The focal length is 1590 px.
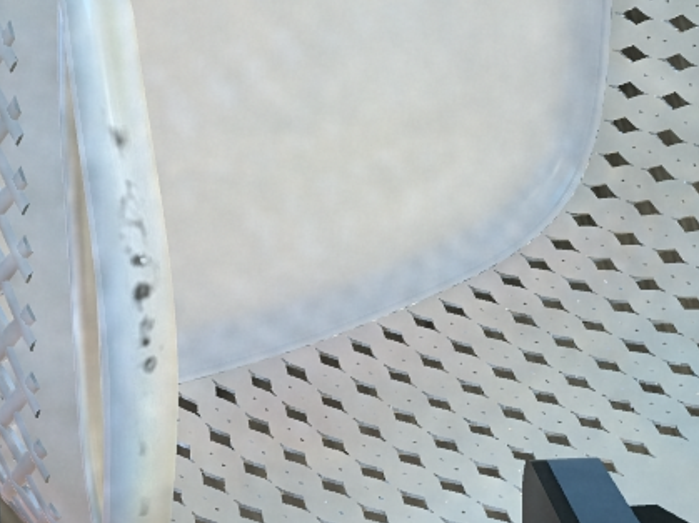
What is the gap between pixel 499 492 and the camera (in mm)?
395

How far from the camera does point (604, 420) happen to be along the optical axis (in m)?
0.42

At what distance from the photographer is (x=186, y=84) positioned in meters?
0.41

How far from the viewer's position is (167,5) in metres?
0.40

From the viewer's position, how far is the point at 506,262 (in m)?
0.49

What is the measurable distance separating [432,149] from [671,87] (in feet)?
0.26

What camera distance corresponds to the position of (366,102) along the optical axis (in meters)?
0.45

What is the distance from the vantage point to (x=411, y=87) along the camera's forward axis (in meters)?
0.46

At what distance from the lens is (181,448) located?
1.474 ft

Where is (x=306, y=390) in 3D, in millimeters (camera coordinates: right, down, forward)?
(-12, 35, 433)

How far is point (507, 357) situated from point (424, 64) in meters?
0.09

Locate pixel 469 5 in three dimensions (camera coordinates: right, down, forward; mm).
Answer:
(36, -76, 467)

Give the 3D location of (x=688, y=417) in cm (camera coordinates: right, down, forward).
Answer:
(9.0, 4.1, 42.5)

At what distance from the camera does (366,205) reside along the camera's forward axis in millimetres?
464

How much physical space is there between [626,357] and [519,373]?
32 millimetres

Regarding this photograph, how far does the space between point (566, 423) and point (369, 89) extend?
10.9 centimetres
